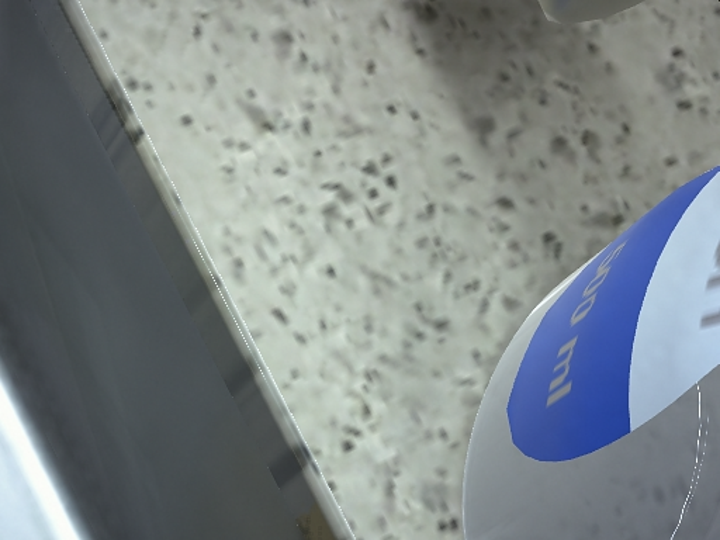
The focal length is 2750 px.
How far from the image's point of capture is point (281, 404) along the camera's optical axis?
55.5 centimetres

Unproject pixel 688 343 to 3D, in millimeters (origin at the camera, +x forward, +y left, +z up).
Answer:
(459, -55, -12)

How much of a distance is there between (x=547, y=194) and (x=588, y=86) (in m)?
0.028

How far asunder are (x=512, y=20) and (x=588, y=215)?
0.046 meters

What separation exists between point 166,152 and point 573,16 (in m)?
0.093

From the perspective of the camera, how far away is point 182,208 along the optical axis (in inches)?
22.08

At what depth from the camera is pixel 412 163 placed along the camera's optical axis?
0.580 metres

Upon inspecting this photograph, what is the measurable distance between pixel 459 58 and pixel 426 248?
0.044 metres

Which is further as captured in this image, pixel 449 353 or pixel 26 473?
pixel 26 473

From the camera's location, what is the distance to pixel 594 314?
503 mm

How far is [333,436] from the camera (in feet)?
1.824

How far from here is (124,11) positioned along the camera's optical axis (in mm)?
570

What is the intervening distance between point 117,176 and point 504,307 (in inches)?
3.42

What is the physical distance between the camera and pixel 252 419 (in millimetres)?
566

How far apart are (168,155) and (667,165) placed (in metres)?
0.112

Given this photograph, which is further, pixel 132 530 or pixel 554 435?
pixel 132 530

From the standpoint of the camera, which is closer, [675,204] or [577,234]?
[675,204]

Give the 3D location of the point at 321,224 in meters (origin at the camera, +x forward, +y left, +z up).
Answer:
(0.569, 0.008, 0.009)

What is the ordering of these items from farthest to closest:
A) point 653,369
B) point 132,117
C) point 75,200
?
1. point 75,200
2. point 132,117
3. point 653,369

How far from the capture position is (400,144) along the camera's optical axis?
0.580 meters

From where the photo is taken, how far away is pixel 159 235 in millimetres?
571

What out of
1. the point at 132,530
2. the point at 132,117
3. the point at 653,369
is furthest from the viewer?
the point at 132,530

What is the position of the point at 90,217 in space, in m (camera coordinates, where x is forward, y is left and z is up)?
(0.610, 0.060, 0.012)
